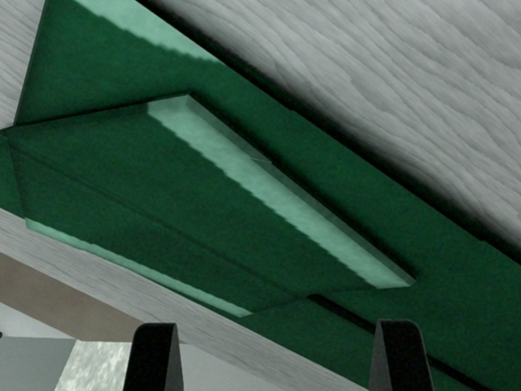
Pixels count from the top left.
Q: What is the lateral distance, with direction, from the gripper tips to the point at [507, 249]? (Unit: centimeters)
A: Measured sideways from the fingers, the position of the point at [507, 249] is 6.6 cm to the right.
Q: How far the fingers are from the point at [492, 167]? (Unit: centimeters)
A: The straight-line distance between the gripper tips and the point at [492, 167] is 7.9 cm.
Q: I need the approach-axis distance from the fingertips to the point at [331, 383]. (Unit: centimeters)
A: The forward distance from the fingertips along the gripper's axis to the point at [331, 383] is 17.1 cm.
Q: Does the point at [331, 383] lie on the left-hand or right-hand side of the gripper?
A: Relative to the end effector, the point at [331, 383] falls on the right.
